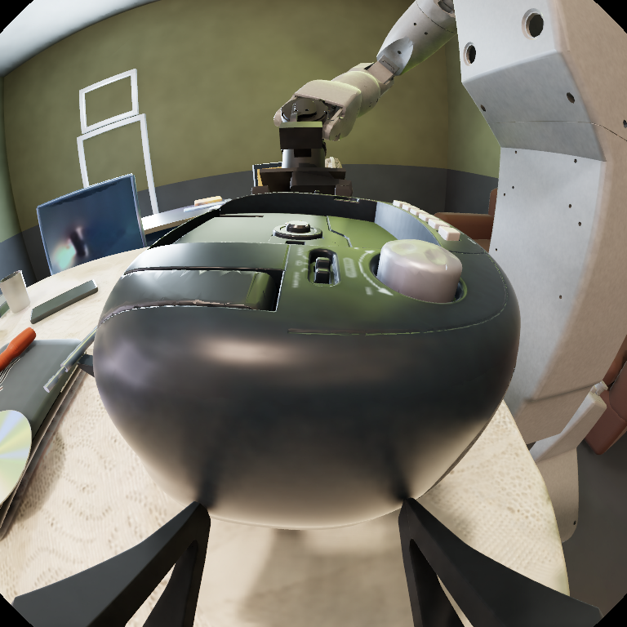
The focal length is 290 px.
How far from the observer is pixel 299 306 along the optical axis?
66mm

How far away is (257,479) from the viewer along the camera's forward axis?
6.3 cm

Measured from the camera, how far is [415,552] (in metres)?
0.067

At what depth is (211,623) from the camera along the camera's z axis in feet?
0.271

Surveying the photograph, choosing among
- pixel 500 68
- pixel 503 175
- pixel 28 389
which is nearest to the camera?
pixel 500 68

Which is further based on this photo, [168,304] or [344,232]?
[344,232]

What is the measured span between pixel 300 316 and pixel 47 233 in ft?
4.319

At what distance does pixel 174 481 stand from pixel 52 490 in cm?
20.2

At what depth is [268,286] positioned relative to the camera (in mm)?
74

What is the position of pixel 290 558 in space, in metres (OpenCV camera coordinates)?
(-0.013, 0.138, 0.122)

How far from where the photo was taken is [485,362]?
0.062 meters

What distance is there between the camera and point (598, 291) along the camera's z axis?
18.3 cm

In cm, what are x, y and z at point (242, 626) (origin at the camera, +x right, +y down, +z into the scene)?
(-3.7, 16.3, 8.3)

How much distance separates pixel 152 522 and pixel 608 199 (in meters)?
0.426

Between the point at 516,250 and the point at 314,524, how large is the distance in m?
0.353

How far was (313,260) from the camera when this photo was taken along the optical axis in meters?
0.093

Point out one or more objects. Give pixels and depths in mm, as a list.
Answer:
- black cd player (313, 364): 57 mm
- red handled screwdriver (18, 345): 224 mm
- black phone (47, 311): 385 mm
- silver metal cup (17, 293): 403 mm
